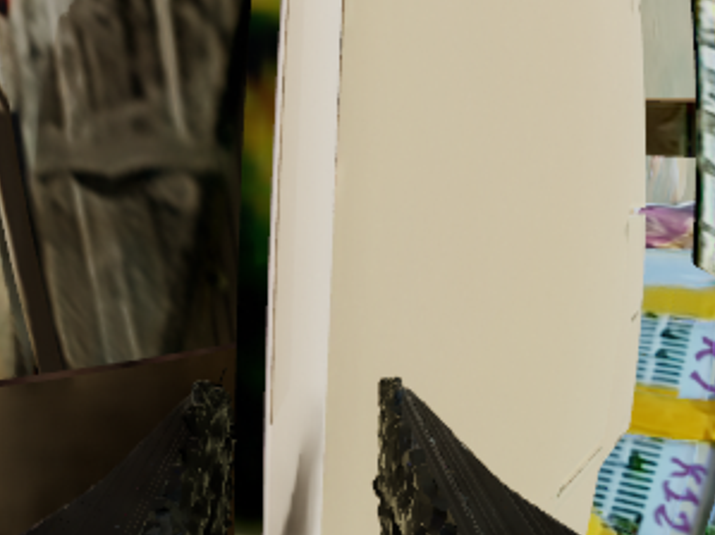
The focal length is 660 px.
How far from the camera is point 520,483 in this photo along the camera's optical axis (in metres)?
0.239

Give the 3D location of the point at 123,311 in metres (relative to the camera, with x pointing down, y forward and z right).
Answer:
(0.017, 0.225, -0.083)

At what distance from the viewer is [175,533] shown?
0.062 metres

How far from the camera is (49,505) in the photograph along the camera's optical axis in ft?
0.283

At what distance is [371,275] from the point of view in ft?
0.463

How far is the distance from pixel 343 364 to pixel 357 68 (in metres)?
0.061

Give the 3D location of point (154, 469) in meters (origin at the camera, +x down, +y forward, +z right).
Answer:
(0.022, 0.066, -0.021)

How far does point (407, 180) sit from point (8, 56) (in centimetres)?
18.1

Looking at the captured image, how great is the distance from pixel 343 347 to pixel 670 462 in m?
0.728

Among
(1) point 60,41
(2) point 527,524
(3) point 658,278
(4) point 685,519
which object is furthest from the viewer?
(3) point 658,278

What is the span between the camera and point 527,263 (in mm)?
215

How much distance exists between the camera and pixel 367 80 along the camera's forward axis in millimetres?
132

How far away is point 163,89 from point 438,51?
7.7 centimetres

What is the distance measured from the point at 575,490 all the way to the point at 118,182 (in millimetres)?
263

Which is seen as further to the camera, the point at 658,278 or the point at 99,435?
the point at 658,278

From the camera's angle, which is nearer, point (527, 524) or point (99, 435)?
point (527, 524)

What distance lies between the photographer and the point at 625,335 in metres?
0.366

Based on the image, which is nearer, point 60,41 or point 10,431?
point 10,431

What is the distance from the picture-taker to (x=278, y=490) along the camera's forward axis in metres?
0.075

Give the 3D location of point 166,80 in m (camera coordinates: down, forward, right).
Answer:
(-0.052, 0.172, -0.053)

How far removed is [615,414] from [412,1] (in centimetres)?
30.7

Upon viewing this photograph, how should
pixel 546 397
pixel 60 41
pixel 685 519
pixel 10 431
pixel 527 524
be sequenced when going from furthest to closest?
pixel 685 519 → pixel 546 397 → pixel 60 41 → pixel 10 431 → pixel 527 524

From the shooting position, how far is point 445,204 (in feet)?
0.540
